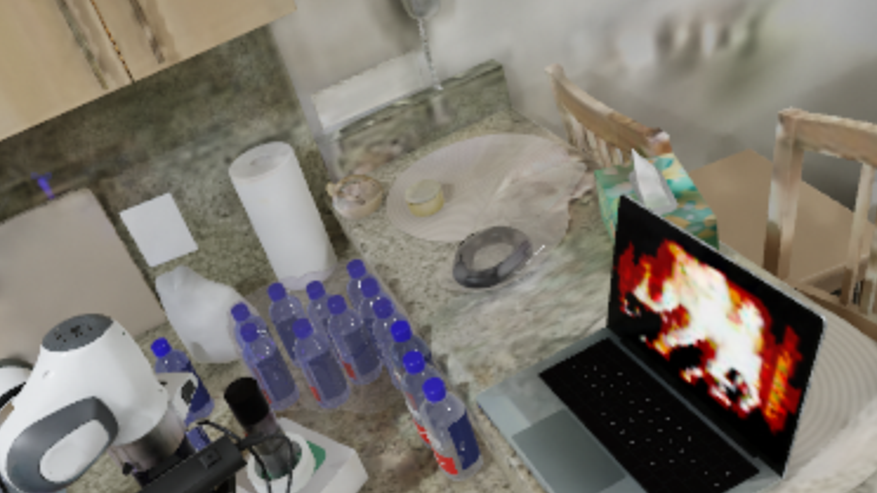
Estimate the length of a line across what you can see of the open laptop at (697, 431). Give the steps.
Actual size ≈ 31.3 cm
Opposite edges: (574, 342), (775, 488)
Size in pixels = √((775 - 574)² + (488 - 342)²) = 248 px
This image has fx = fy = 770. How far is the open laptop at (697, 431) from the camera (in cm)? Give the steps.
Depth = focal length · actual size / size in pixels = 770 · 31.3 / 248 = 97.2 cm
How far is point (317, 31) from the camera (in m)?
1.582
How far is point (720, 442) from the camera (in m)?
0.902
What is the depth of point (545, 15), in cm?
171.5
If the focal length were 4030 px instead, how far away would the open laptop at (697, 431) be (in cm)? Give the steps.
Depth = focal length · actual size / size in pixels = 4030 · 31.3 / 248 = 508.6 cm
